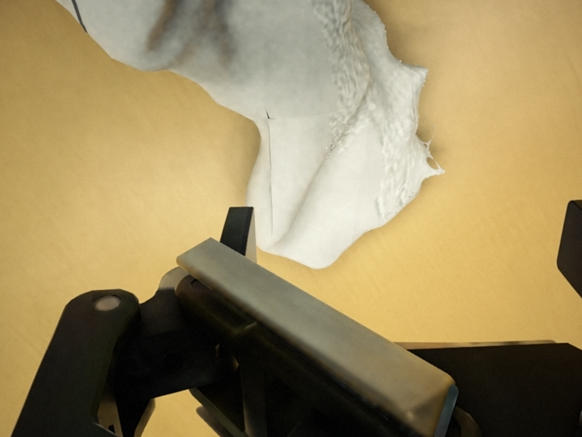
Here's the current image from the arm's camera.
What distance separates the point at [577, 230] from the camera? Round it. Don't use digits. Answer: Fifteen centimetres.
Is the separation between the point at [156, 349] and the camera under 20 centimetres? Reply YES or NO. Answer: YES.
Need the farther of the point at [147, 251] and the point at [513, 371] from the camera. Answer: The point at [147, 251].
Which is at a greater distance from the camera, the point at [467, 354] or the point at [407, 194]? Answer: The point at [407, 194].
